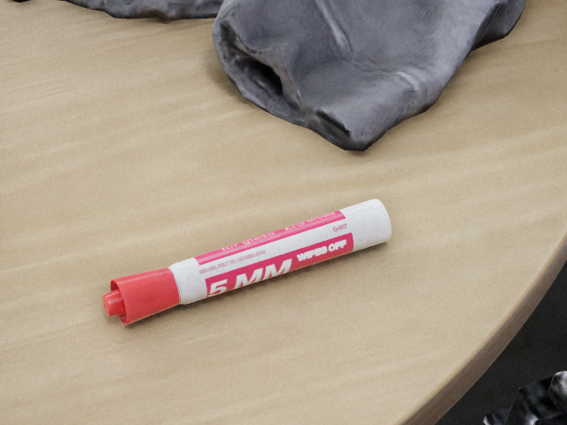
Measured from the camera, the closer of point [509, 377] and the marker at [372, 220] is the marker at [372, 220].
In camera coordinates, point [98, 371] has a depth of 66.4 centimetres.
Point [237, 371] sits 66.9 centimetres from the camera.
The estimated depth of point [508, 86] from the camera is 78.0 centimetres.
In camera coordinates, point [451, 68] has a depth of 75.9 centimetres.
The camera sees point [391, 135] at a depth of 75.5 centimetres.
